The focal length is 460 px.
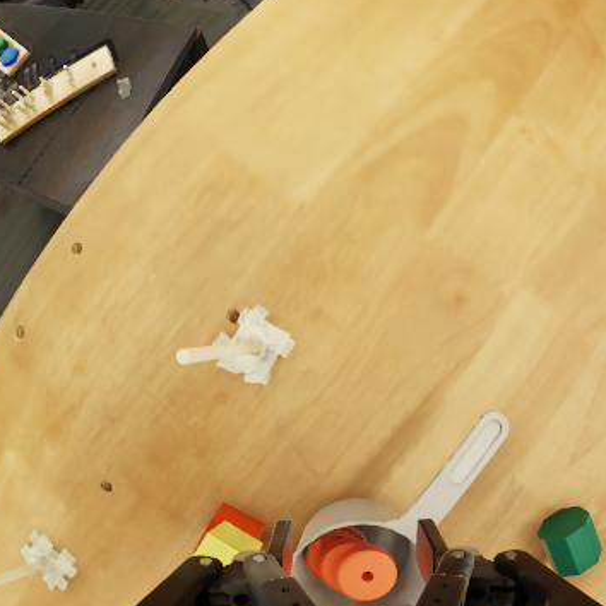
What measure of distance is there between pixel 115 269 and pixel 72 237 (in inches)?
1.86

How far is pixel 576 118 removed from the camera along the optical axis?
30.2 centimetres

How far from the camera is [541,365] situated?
0.949 ft

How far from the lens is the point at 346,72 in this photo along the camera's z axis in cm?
31.5

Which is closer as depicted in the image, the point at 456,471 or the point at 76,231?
the point at 456,471

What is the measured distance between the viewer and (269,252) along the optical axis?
0.307 metres

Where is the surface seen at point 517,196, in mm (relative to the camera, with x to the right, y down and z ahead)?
(154, -77, 300)

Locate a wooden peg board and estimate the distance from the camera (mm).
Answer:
(40, 98), 583 mm

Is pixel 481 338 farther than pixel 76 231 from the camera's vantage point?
No

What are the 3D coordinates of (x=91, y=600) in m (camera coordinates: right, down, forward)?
(-0.175, 0.240, 0.294)

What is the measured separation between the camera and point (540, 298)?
0.293m

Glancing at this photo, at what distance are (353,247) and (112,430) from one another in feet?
0.701

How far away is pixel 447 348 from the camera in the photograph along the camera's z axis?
29.5 centimetres

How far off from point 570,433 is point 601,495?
0.063 meters

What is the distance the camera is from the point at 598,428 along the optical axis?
0.926 feet

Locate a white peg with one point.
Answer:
(257,346)

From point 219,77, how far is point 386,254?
0.185 meters

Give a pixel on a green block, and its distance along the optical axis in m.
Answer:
(558,536), 0.248 m

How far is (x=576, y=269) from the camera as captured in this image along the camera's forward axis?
293 millimetres
